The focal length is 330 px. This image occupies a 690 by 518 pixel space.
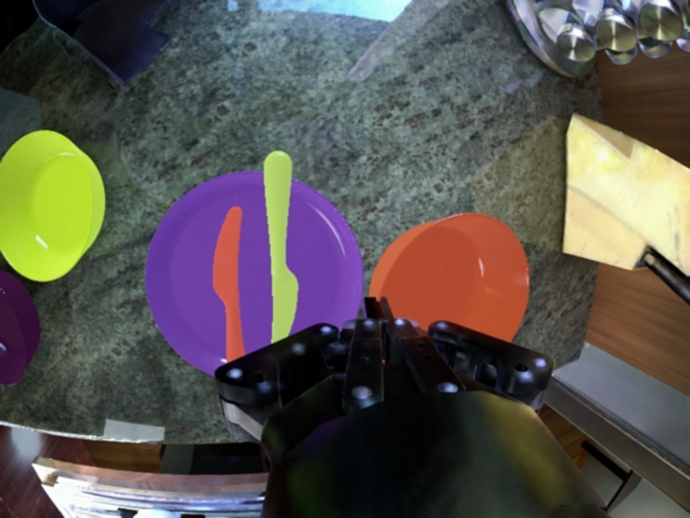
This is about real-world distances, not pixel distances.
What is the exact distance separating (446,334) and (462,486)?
0.332 feet

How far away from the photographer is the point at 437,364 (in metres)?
0.102

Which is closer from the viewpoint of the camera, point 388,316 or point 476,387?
point 476,387

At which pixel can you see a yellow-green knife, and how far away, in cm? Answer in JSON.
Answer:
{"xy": [287, 304], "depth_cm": 27.8}

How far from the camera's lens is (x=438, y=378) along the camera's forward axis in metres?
0.094

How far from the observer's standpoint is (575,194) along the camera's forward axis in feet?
1.081

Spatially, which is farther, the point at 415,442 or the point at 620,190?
the point at 620,190

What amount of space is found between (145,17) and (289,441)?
1.097ft

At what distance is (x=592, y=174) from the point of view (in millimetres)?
298

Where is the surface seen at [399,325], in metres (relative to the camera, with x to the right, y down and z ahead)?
(0.024, 0.029, 0.141)

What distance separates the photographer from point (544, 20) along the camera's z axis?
0.880 ft

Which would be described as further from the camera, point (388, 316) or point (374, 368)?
point (388, 316)

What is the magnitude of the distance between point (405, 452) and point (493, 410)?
19 millimetres

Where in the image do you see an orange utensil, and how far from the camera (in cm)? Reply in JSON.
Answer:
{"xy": [224, 283], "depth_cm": 25.8}

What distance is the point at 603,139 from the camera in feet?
0.893

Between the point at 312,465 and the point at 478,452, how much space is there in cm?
2.8

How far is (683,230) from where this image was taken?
189 millimetres

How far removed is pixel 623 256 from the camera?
266 mm

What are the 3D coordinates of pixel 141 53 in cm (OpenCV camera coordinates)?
(-17.8, -17.9, 20.8)

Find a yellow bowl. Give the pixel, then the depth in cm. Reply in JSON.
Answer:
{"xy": [37, 225], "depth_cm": 21.0}

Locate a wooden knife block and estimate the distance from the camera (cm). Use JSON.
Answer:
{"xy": [632, 183], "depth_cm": 24.5}
